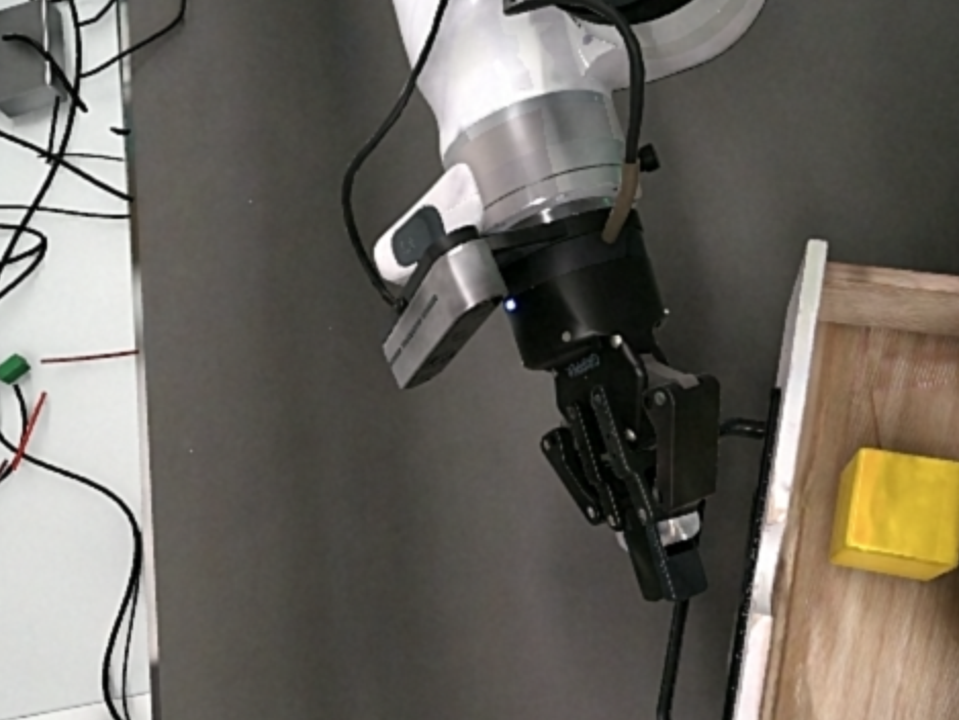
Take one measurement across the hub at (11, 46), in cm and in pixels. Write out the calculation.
Real size ~ 10.0 cm
Edge pixels: (9, 6), (15, 116)
Size in the image = sqrt((15 - 9)**2 + (116 - 6)**2) = 110 px
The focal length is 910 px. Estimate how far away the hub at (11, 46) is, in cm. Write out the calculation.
Depth = focal length * real size / size in the image = 910 * 10.0 / 110 = 82.7 cm
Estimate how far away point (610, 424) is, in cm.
42.3
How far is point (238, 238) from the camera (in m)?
0.72
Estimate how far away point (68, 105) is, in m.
0.79
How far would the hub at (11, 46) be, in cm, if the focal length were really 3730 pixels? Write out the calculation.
Depth = focal length * real size / size in the image = 3730 * 10.0 / 110 = 339.1 cm
